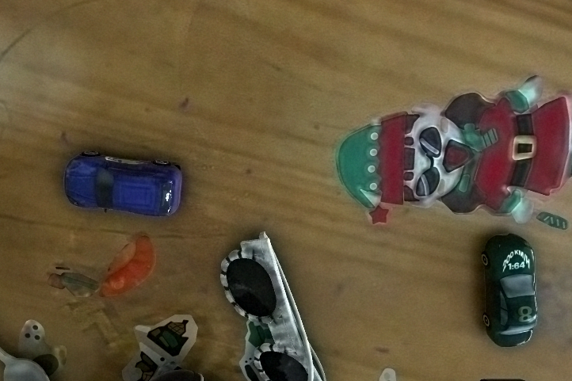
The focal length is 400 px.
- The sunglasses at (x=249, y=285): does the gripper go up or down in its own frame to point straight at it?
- To aim directly at the sunglasses at (x=249, y=285), the end effector must shift, in its own frame, down.
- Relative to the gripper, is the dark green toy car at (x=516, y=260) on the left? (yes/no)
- No.
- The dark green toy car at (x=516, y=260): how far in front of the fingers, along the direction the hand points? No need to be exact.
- That'd be 16 cm.
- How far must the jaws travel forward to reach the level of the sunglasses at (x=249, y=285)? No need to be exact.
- 16 cm in the pointing direction.
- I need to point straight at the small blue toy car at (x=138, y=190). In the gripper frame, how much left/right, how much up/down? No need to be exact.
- The in-plane displacement from the gripper axis to the small blue toy car at (x=138, y=190) amounts to 5 cm to the left and 1 cm down.
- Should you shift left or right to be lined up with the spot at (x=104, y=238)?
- Should be left.
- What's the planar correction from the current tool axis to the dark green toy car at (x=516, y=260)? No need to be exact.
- You'd move 17 cm to the right and 6 cm down.
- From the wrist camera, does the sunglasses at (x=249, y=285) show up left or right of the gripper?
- Right for the sunglasses at (x=249, y=285).
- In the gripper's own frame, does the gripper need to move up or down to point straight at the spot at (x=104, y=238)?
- For pointing at the spot at (x=104, y=238), the required vertical shift in the gripper's frame is down.
